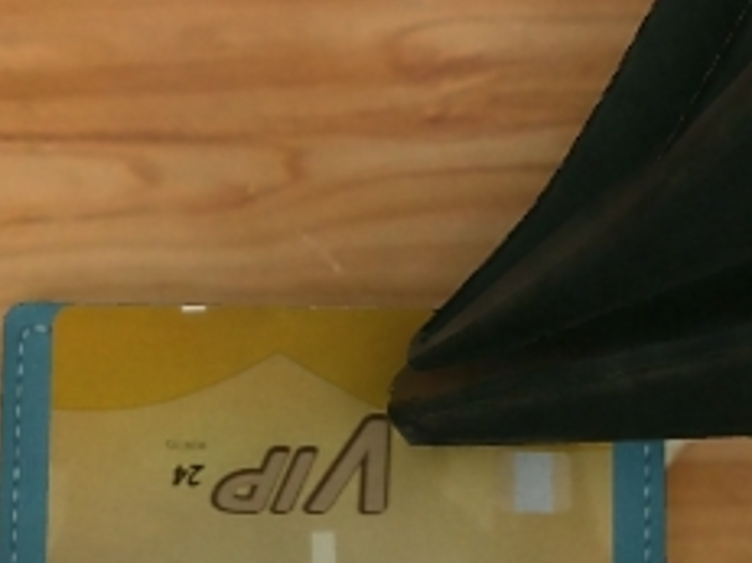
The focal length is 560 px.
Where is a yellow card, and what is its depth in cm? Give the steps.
Pixel: (190, 427)
Edges: (49, 483), (611, 491)
Size in pixels = sqrt((611 - 49)^2 + (491 - 483)^2) = 562 px
Real size: about 8.5 cm
Depth = focal length * real size / size in pixels = 560 * 8.5 / 562 = 8.5 cm
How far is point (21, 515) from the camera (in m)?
0.086
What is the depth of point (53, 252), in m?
0.092
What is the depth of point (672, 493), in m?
0.091
